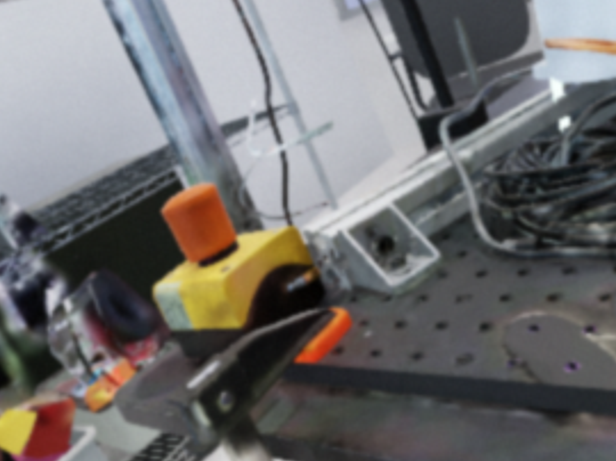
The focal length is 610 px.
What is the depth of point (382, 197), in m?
0.402
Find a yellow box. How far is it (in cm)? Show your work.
Position in the image: (222, 313)
Endpoints: (153, 295), (296, 226)
Size in the image = √((296 − 153)² + (295 − 226)²) = 159 px
True size ≈ 10.2 cm
Distance from the camera = focal length × true size / size in the image = 610 × 10.2 / 159 = 39.1 cm
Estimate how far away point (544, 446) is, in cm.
22.4
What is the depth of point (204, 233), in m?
0.376
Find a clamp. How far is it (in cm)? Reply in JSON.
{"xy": [224, 402], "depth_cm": 27.2}
